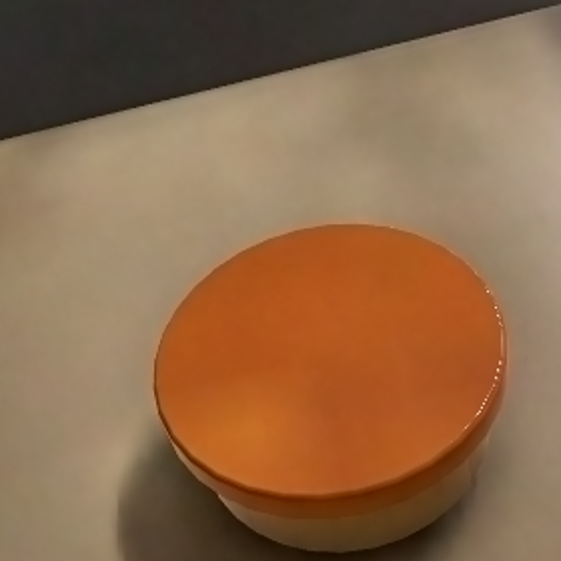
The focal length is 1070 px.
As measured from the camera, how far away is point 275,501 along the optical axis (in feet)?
0.680

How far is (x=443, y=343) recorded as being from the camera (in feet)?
0.734

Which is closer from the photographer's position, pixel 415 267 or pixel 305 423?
pixel 305 423

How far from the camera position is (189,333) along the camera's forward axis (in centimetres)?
23.9

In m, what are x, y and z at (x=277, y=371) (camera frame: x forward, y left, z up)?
(0.227, 0.001, -0.019)

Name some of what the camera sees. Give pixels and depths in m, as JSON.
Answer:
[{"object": "small round container", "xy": [405, 365], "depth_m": 0.222}]

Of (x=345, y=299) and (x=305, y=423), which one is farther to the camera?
(x=345, y=299)

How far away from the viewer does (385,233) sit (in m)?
0.250

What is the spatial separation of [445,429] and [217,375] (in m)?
0.051

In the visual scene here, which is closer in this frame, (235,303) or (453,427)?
(453,427)

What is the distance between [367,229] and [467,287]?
0.101 ft

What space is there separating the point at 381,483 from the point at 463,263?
5.9 centimetres

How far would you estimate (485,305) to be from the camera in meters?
0.229

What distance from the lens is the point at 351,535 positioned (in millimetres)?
222

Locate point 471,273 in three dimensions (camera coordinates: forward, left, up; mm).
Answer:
(236, -42, 1)

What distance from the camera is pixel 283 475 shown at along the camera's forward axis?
0.208 m

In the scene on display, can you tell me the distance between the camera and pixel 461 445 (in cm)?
20.8
